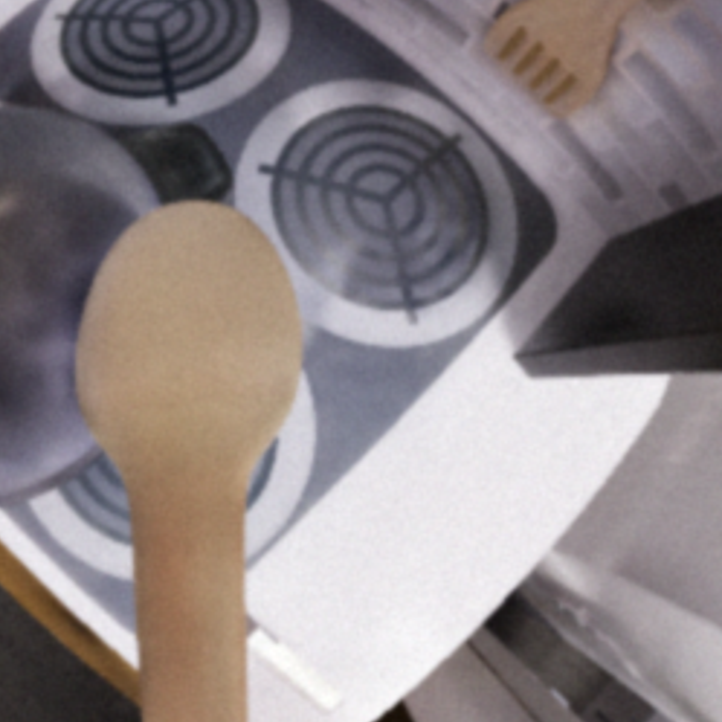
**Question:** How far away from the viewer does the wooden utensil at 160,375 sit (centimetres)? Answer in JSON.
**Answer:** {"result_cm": 8.7}

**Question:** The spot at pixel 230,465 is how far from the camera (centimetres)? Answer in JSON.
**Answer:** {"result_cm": 8.3}

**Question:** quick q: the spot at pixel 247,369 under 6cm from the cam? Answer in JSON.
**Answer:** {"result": false}

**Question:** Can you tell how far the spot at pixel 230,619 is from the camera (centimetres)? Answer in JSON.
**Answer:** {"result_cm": 7.5}

